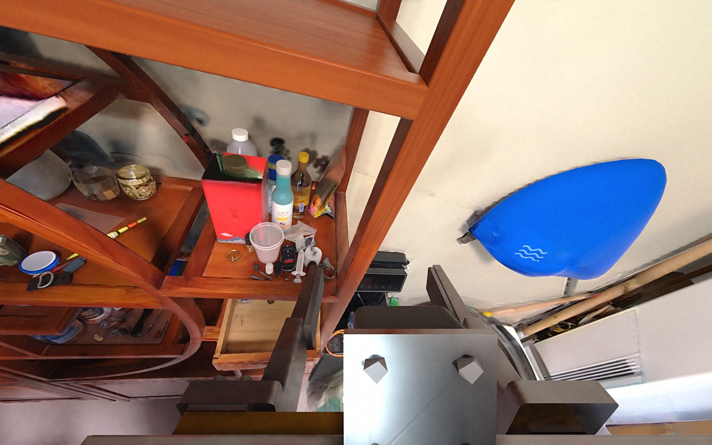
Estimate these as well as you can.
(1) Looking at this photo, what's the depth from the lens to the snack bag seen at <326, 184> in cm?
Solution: ~54.3 cm
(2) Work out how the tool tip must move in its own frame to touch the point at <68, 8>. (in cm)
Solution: 18.6 cm left, then 14.4 cm up, then 7.4 cm forward
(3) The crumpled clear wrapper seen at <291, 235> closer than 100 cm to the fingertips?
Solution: yes
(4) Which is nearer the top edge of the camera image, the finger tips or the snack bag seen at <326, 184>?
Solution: the snack bag seen at <326, 184>
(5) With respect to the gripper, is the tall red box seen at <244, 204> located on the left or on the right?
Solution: left
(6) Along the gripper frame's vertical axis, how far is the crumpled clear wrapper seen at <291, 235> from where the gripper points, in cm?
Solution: 16.9 cm down
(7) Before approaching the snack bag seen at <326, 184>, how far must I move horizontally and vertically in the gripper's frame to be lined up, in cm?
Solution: 7.8 cm left, then 7.0 cm down
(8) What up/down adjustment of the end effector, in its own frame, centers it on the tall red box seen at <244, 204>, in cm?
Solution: 6.9 cm down
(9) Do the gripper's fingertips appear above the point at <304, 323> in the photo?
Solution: yes
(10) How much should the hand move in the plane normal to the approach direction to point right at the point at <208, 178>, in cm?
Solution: 25.0 cm left, then 1.6 cm down
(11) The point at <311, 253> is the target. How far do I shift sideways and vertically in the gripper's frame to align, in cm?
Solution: 10.4 cm left, then 18.5 cm down
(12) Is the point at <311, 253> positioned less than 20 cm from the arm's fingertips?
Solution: no
